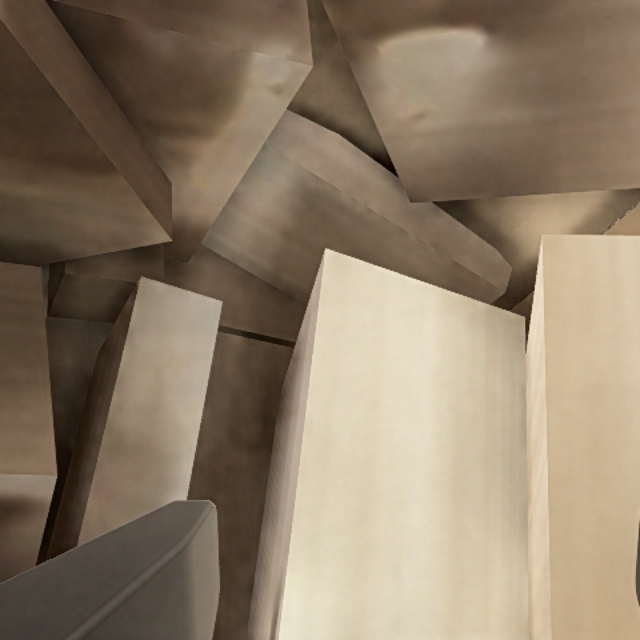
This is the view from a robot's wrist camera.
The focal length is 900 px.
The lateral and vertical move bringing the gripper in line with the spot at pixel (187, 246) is 5.4cm left and 0.8cm up.
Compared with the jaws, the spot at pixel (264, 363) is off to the left.
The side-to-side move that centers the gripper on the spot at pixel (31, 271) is 7.7cm left.
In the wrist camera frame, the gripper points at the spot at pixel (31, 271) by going up.
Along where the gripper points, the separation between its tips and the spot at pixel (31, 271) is 10.8cm.
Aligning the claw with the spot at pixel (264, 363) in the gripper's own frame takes 3.3cm left and 2.5cm down.
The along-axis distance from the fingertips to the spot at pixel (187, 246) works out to 16.5cm.
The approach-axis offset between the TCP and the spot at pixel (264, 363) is 16.4cm.
